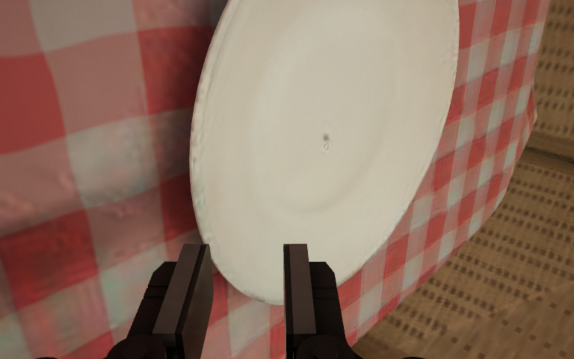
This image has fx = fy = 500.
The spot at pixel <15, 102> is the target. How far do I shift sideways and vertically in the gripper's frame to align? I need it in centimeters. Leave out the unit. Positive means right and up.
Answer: [-7.3, 4.1]
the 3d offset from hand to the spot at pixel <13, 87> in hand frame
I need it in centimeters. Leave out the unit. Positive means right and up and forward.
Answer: [-7.2, 4.6, 3.8]
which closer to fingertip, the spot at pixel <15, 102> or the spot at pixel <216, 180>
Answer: spot at pixel <216, 180>
